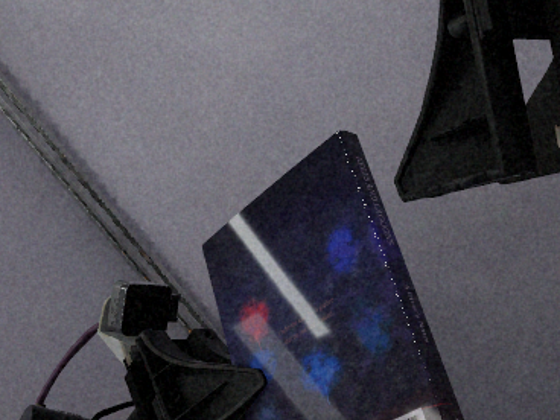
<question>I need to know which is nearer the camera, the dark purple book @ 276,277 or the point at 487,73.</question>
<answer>The point at 487,73</answer>
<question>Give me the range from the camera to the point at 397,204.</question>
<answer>80.7 centimeters</answer>
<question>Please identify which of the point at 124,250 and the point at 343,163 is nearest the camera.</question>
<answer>The point at 343,163</answer>
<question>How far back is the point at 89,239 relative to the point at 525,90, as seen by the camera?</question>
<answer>39.5 centimeters</answer>
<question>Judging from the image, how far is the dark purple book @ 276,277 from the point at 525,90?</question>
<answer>36.2 centimeters</answer>
